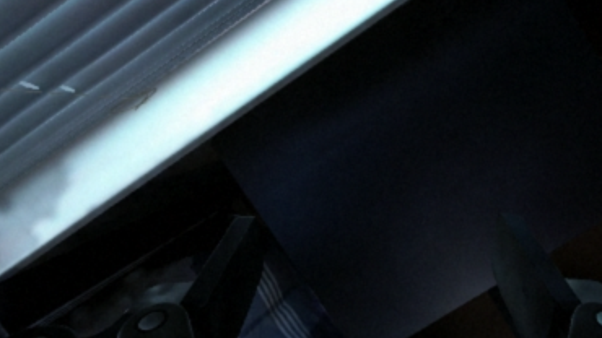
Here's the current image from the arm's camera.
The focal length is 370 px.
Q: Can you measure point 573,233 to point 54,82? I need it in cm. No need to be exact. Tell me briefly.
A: 54cm or so.
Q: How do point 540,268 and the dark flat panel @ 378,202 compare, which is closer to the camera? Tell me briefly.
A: Should be point 540,268.
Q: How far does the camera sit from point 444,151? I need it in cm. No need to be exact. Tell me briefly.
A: Approximately 45cm.
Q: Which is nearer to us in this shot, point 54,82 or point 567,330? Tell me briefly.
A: The nearer one is point 567,330.
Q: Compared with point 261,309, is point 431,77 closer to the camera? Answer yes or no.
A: yes
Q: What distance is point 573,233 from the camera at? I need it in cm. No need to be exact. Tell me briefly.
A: Roughly 42cm from the viewpoint.
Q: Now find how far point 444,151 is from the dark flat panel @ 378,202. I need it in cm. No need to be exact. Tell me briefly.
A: I'd say 11cm.
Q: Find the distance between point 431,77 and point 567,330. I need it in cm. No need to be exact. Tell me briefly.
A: About 42cm.
